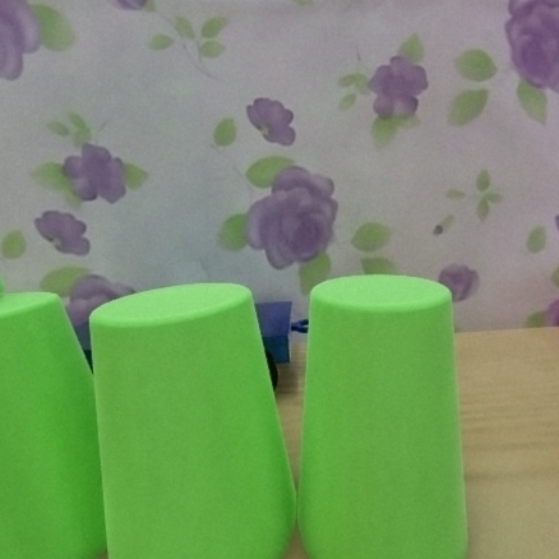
For my depth test, please say which of the green cup at (374, 380) and the point at (530, 343) is the farther object.
The point at (530, 343) is further.
The green cup at (374, 380) to the point at (153, 398), how far (mm)?
My estimate is 53 millimeters.
depth from camera for the point at (58, 405)
(Unit: mm)
98 millimeters from the camera.
Distance of the point at (148, 360) from the lens (mm)?
About 71 millimeters from the camera.
